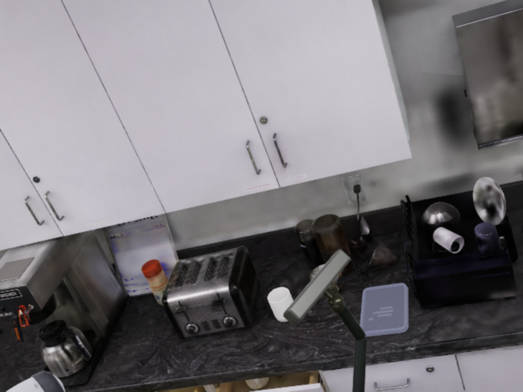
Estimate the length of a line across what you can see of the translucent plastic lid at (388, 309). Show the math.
Actual size ≈ 15.1 cm
Edges: (361, 309), (408, 309)
Size in pixels = 408 - 361 = 47 px
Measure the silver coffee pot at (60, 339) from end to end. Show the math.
Actual size ≈ 20.1 cm
Edges: (48, 323), (78, 371)
Size in pixels = √((78 - 48)² + (371 - 323)²) = 57 px
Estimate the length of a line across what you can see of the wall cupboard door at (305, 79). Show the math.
Actual size ≈ 40.2 cm
Edges: (246, 95), (387, 59)
Size in pixels = √((387 - 246)² + (95 - 59)²) = 146 px
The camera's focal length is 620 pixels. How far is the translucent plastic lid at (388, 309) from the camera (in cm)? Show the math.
Distance from the camera = focal length × actual size / size in pixels = 620 × 15.1 / 47 = 199.2 cm
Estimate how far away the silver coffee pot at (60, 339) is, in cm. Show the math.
Distance from the camera = focal length × actual size / size in pixels = 620 × 20.1 / 57 = 218.6 cm
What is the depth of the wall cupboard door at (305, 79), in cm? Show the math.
Distance from the camera = focal length × actual size / size in pixels = 620 × 40.2 / 146 = 170.7 cm
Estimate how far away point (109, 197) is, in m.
2.037
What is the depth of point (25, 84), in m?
1.864
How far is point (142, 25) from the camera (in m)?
1.712
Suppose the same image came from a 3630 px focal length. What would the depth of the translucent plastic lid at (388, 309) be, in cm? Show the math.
Distance from the camera = focal length × actual size / size in pixels = 3630 × 15.1 / 47 = 1166.2 cm
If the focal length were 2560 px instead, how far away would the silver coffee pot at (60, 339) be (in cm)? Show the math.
Distance from the camera = focal length × actual size / size in pixels = 2560 × 20.1 / 57 = 902.7 cm
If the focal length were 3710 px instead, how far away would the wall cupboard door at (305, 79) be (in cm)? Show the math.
Distance from the camera = focal length × actual size / size in pixels = 3710 × 40.2 / 146 = 1021.5 cm
